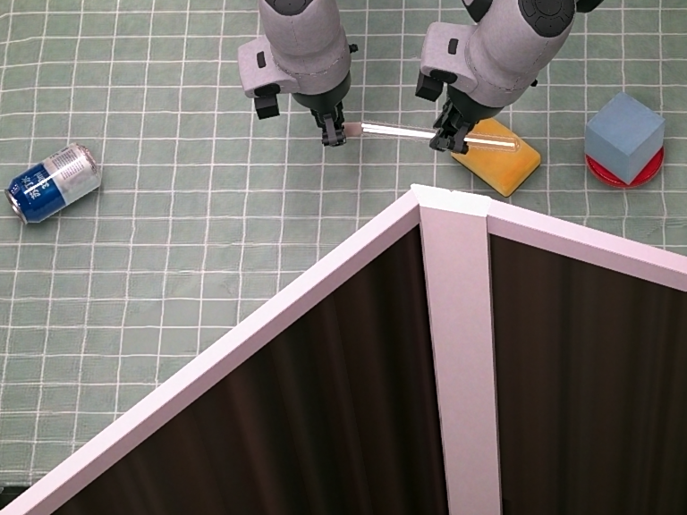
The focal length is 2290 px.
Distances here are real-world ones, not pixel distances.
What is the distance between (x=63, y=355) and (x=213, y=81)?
1.395ft

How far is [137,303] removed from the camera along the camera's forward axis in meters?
2.839

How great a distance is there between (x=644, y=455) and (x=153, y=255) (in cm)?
102.1

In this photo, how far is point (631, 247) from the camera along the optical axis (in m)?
1.676

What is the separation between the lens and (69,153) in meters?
2.873

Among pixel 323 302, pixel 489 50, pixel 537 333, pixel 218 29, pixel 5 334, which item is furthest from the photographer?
pixel 218 29

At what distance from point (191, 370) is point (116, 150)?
131.7cm

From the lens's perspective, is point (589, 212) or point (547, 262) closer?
point (547, 262)

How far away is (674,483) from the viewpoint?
2.023 m

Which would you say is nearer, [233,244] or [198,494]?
[198,494]

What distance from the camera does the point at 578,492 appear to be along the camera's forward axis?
2127 mm

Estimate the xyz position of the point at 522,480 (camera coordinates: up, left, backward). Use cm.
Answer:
(-21.0, -16.9, -215.5)

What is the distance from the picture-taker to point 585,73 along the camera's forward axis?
2.940 meters

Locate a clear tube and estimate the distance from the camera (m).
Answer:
[384, 132], 2.810 m

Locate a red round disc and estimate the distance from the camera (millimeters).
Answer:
[646, 174], 2852 millimeters

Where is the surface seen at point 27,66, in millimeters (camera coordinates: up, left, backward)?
(252, 417, -3013)

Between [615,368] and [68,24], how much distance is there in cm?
137.6

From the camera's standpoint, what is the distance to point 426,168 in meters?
2.894

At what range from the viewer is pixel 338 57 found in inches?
102.98

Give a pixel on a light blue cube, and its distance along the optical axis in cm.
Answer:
(607, 140), 280.0 cm
